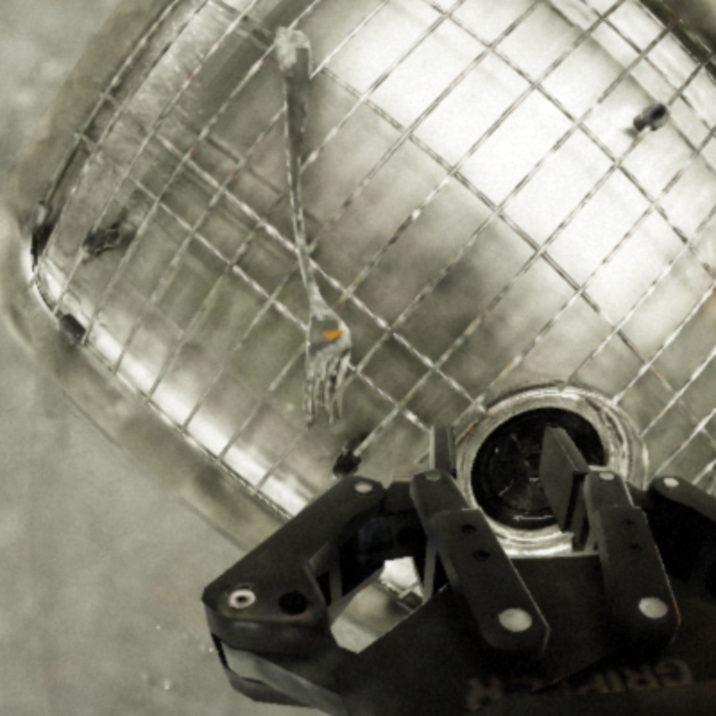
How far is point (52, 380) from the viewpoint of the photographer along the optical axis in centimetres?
23.0

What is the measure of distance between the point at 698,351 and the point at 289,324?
23.6cm

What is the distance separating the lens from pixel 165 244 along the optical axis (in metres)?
0.246

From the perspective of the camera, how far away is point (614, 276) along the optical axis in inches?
8.66

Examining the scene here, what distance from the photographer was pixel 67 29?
0.536 ft

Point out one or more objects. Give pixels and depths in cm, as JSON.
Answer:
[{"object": "fork", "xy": [296, 47], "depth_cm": 18.5}]

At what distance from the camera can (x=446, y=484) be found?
116 millimetres

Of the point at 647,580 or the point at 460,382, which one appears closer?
the point at 647,580

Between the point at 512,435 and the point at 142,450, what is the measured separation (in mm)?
215

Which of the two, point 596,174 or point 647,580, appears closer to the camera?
point 647,580

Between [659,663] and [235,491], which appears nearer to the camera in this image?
[659,663]

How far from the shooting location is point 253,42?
0.211 m

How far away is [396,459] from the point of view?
0.262 metres

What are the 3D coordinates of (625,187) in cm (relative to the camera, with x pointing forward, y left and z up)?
(20.6, -13.7, 9.1)

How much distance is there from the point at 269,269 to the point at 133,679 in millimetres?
204

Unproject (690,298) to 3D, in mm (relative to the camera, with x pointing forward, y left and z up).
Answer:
(215, -185, 35)

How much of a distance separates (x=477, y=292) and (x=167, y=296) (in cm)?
17.1

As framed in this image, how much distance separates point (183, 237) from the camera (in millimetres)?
244
